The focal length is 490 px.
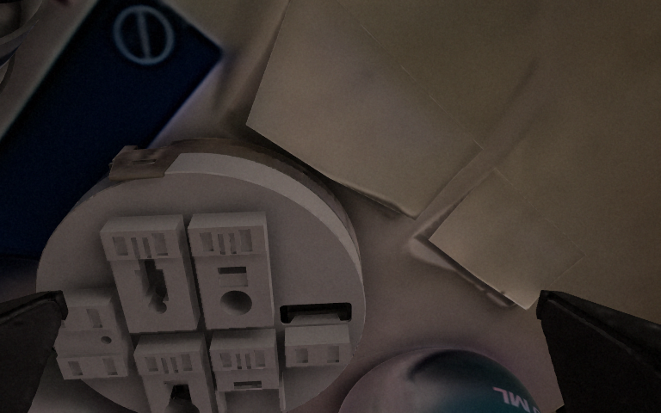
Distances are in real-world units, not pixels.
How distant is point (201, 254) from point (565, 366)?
0.315ft

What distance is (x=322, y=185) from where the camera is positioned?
165 mm

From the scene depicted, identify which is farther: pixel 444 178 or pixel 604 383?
pixel 444 178

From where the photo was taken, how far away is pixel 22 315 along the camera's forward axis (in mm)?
74

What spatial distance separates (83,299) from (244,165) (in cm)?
6.3

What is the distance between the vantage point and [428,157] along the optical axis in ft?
0.543

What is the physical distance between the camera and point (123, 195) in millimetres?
137

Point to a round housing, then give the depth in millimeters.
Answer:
(138, 167), 137 millimeters

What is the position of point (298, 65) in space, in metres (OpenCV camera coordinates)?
(-0.010, -0.043, 0.148)

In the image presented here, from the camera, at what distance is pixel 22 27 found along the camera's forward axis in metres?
0.097

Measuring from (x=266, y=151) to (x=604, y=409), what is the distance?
4.66 inches

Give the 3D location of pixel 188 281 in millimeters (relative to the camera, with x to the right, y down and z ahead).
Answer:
(-42, 22, 144)

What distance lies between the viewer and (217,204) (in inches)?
5.50

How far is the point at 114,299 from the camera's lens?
0.149m

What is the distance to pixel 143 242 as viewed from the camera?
135 mm

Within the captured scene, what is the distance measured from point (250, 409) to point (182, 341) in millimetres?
43

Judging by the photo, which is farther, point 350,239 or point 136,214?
point 350,239
